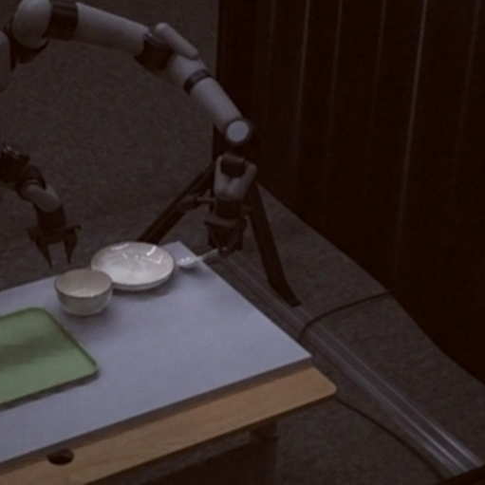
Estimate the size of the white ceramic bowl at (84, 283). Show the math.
Actual size ≈ 10.9 cm
Edge pixels: (56, 293), (111, 293)
Size in pixels = 111 - 56 = 55 px
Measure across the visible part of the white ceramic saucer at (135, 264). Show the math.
Actual size ≈ 17.7 cm
Edge pixels: (90, 266), (174, 266)
Size in pixels = 174 - 90 = 84 px
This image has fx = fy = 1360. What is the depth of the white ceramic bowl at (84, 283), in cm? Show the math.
Distance = focal length · actual size / size in pixels = 1360 · 10.9 / 55 = 269.5 cm
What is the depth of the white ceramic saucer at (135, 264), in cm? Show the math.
Distance = focal length · actual size / size in pixels = 1360 · 17.7 / 84 = 286.6 cm
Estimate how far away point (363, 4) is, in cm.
383.2
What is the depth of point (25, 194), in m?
2.559
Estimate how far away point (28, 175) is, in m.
2.551
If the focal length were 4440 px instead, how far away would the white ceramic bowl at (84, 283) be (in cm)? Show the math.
Distance = focal length · actual size / size in pixels = 4440 · 10.9 / 55 = 879.9 cm
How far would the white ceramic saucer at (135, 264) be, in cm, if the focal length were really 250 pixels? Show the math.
Distance = focal length · actual size / size in pixels = 250 · 17.7 / 84 = 52.7 cm
